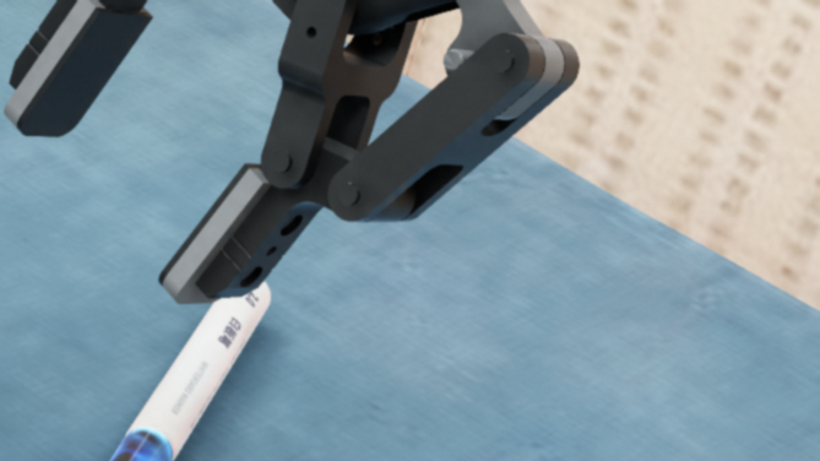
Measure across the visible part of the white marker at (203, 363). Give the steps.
True size: about 1.5 cm
Opposite edges: (182, 349), (224, 377)
Size in the image = sqrt((224 - 182)^2 + (377 - 349)^2) = 50 px
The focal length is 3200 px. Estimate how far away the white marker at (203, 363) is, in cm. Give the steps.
Distance from the camera = focal length * true size / size in the image = 3200 * 1.5 / 50 = 96.0 cm
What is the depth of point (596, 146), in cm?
155.5
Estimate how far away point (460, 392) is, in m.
0.985
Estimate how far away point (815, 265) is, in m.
1.500
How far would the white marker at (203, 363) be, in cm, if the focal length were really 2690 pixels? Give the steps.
Distance from the camera = focal length * true size / size in the image = 2690 * 1.5 / 50 = 80.7 cm
